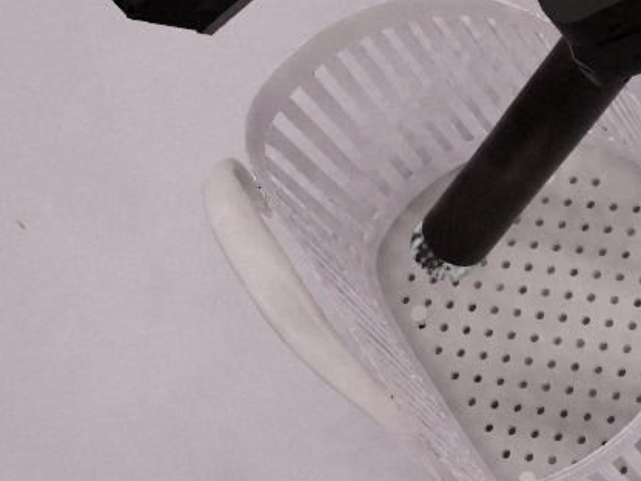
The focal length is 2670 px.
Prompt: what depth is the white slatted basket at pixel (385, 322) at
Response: 750 millimetres

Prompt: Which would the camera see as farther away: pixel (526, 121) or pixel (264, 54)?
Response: Pixel (264, 54)

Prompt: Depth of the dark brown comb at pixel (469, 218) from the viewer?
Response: 668 millimetres

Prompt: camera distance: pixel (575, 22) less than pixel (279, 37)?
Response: Yes

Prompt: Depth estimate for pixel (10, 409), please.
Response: 794 millimetres

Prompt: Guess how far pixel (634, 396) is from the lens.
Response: 724 millimetres

